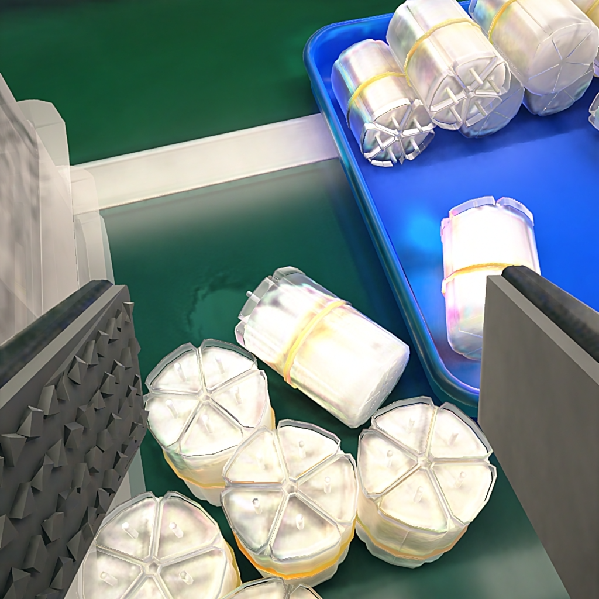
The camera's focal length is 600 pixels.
Need depth of the spot at pixel (413, 330) from the camera.
1) 49.6 centimetres
2) 5.2 centimetres
3) 23.4 centimetres
4) 11.0 centimetres
-> 3) 23.4 centimetres
depth of the spot at pixel (510, 365)
1) 7.7 centimetres
2) 12.0 centimetres
-> 1) 7.7 centimetres
How far into the scene is the spot at pixel (504, 387), counting from the camera?
1) 8.0 centimetres
2) 4.3 centimetres
-> 1) 8.0 centimetres
